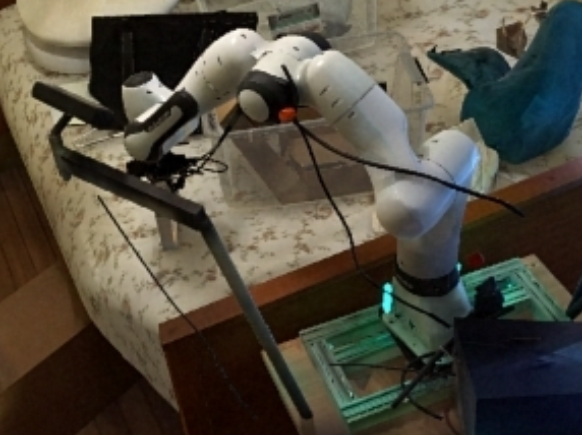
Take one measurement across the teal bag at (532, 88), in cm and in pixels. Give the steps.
True size: about 35.2 cm
Edges: (502, 18), (557, 145)
Size in the image = sqrt((557 - 502)^2 + (145 - 18)^2) = 138 px
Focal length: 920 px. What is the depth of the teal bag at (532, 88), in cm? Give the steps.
Depth = focal length * true size / size in the image = 920 * 35.2 / 138 = 234.7 cm
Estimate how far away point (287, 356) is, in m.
1.881
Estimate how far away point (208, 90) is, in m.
1.772
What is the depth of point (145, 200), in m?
1.437
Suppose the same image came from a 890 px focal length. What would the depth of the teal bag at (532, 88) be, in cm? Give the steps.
Depth = focal length * true size / size in the image = 890 * 35.2 / 138 = 227.0 cm
